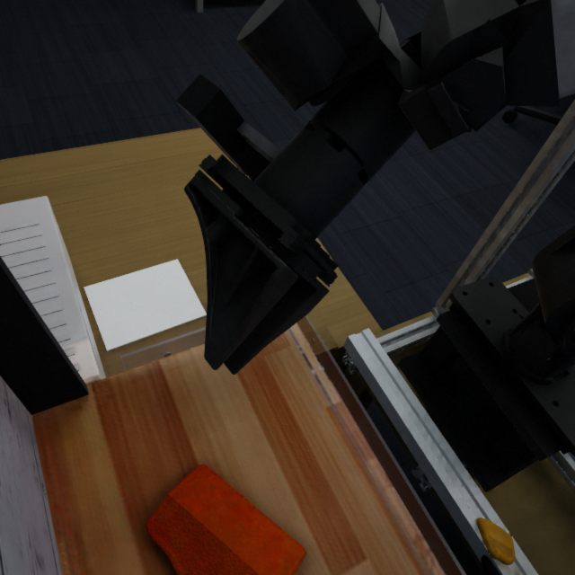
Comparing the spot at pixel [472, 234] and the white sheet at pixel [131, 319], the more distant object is the spot at pixel [472, 234].
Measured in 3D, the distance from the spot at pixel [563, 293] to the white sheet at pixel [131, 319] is 51 centimeters.
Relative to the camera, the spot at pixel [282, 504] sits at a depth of 38 centimeters.
